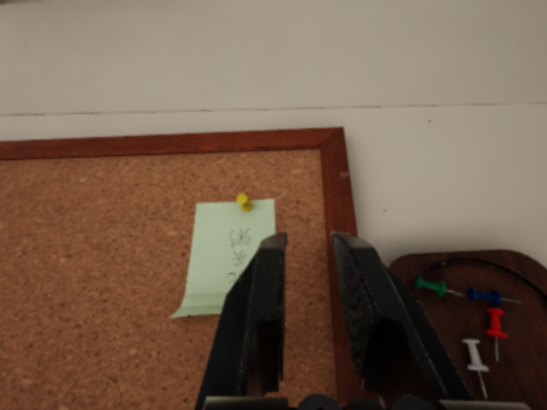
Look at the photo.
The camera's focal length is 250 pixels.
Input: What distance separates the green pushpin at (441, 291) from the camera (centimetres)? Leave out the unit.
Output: 12.3
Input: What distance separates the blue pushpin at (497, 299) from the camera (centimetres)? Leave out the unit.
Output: 11.8
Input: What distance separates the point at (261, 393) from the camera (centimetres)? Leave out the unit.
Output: 6.4
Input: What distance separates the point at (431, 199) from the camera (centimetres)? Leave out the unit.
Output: 16.5
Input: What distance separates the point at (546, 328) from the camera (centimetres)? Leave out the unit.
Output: 11.6
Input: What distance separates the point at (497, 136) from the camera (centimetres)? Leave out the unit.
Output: 18.3
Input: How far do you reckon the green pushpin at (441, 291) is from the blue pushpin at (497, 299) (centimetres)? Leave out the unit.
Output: 2.6
